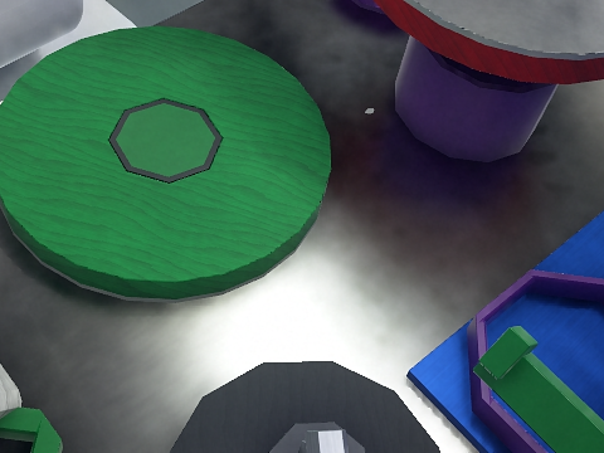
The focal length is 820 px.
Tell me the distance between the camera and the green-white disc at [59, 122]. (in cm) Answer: That's 34.4 cm.
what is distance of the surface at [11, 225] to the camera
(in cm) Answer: 32.2 cm or so.
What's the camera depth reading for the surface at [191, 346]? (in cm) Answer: Around 31.0 cm.
